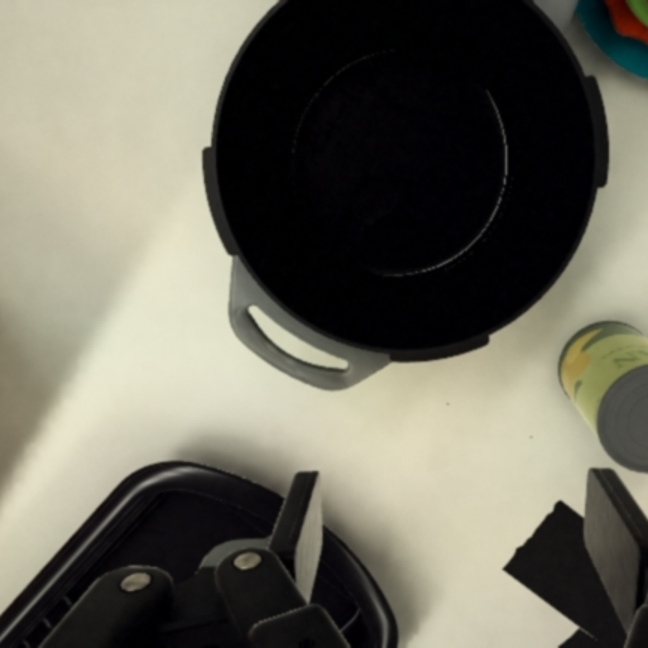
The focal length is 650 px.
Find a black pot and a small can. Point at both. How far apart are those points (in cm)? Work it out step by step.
Black pot: at (384, 195), depth ≈ 26.9 cm
Small can: at (641, 378), depth ≈ 23.4 cm
Difference in the image plane ≈ 12.0 cm
Depth difference = 26.9 - 23.4 = 3.5 cm
Total distance = √(difference in the image plane² + depth difference²) = √(12.0² + 3.5²) = 12.5 cm
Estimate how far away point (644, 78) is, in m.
0.265
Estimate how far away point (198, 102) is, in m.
0.264
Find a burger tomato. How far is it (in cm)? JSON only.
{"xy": [620, 23], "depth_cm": 24.2}
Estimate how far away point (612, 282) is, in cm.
28.7
